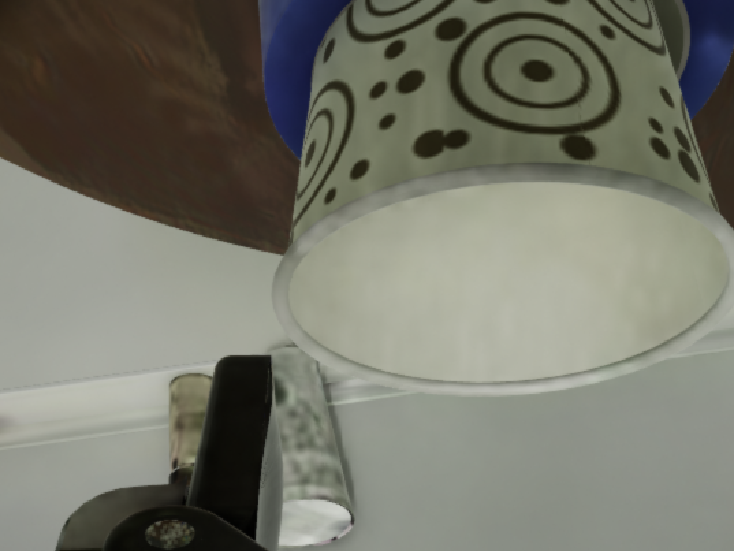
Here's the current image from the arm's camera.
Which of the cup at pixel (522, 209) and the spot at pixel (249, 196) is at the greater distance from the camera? the spot at pixel (249, 196)
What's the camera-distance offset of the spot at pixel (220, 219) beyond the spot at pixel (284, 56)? about 13.4 inches
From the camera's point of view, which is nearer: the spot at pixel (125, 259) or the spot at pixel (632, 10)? the spot at pixel (632, 10)
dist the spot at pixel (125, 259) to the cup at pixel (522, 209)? about 36.8 inches
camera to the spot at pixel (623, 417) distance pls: about 43.4 inches
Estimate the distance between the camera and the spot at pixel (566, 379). about 10.5 inches
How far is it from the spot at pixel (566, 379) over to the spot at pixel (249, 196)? about 13.0 inches
